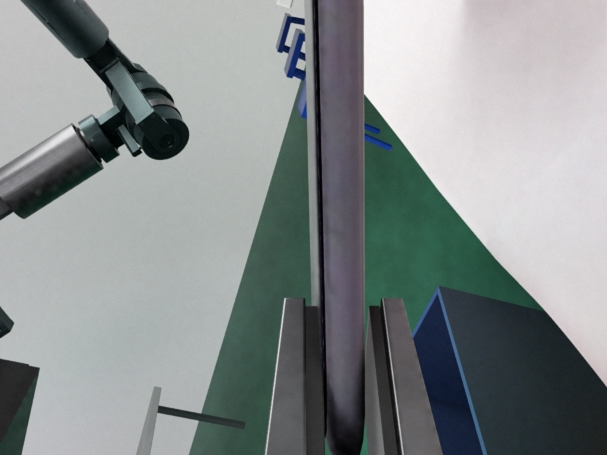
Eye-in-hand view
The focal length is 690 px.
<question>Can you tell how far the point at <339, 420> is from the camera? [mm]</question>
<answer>118 millimeters</answer>
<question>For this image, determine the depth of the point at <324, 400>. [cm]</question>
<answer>12 centimeters</answer>
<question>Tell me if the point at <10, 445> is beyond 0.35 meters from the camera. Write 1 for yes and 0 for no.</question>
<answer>1</answer>
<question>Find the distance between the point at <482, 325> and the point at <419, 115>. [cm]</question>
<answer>76 centimeters</answer>
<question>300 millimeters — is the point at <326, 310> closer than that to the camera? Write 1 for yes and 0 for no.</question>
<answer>1</answer>
